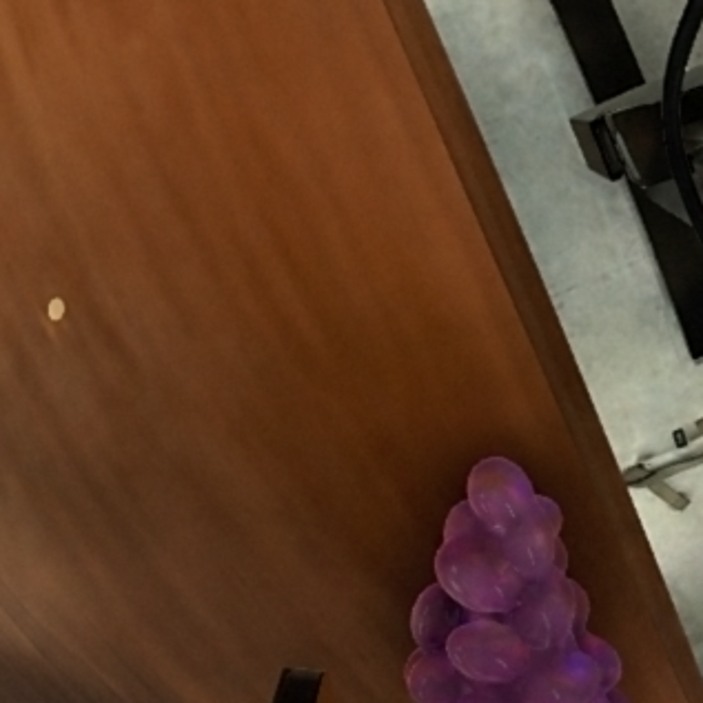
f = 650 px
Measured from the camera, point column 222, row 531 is 0.121 m away.
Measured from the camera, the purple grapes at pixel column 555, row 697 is 0.081 m away.
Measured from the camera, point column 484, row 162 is 0.092 m away.
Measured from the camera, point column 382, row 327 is 0.099 m away.
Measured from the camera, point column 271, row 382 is 0.106 m away.
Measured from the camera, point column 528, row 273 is 0.096 m away.
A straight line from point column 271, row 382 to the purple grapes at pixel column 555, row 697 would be 0.065 m long.
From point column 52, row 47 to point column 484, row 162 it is 0.074 m.
